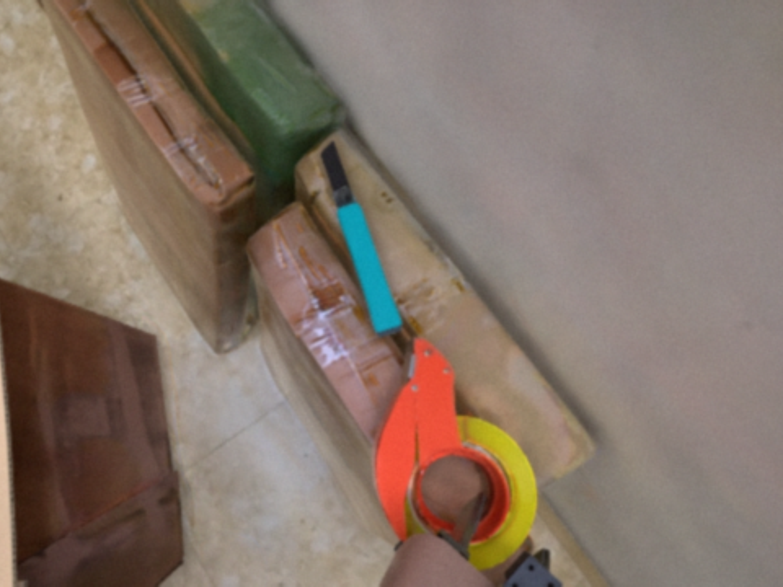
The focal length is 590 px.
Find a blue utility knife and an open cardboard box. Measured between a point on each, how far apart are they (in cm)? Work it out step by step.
Blue utility knife: pixel (366, 251), depth ≈ 58.4 cm
Open cardboard box: pixel (92, 457), depth ≈ 83.1 cm
Gap across the image ≈ 45.9 cm
Depth gap = 83.1 - 58.4 = 24.7 cm
Distance = sqrt(gap across the image^2 + depth gap^2) = sqrt(45.9^2 + 24.7^2) = 52.1 cm
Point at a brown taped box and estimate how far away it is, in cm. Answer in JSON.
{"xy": [163, 139], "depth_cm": 63.7}
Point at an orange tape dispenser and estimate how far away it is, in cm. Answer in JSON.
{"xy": [411, 434], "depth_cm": 50.5}
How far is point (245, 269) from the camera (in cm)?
84.8
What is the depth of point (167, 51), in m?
0.75
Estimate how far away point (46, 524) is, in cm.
68.3
